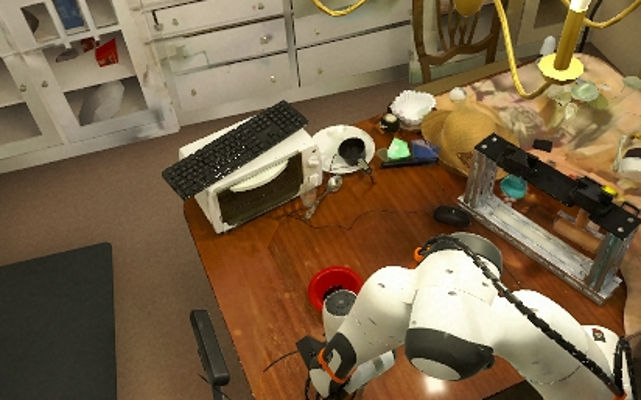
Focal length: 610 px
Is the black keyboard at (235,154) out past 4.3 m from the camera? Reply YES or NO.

NO

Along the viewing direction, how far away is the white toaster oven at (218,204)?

1.76 m

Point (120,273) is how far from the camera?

2.71 m

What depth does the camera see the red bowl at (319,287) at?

1.69 m

